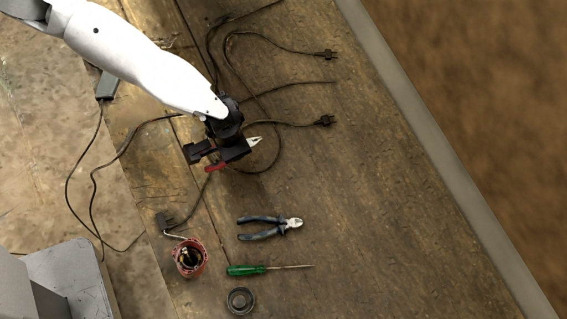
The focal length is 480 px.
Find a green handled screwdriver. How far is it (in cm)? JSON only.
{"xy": [252, 269], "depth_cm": 111.5}
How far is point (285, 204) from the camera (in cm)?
121.4
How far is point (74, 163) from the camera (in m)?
2.08
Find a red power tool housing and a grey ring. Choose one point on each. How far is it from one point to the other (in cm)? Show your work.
Red power tool housing: pixel (191, 273), depth ≈ 100.9 cm
Grey ring: pixel (250, 307), depth ≈ 109.8 cm
Gap in the image plane ≈ 15.2 cm
Depth gap = 109.8 - 100.9 = 8.9 cm
Straight-line distance = sqrt(gap in the image plane^2 + depth gap^2) = sqrt(15.2^2 + 8.9^2) = 17.6 cm
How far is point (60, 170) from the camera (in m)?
2.06
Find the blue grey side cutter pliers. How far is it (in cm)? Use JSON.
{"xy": [249, 237], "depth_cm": 114.8}
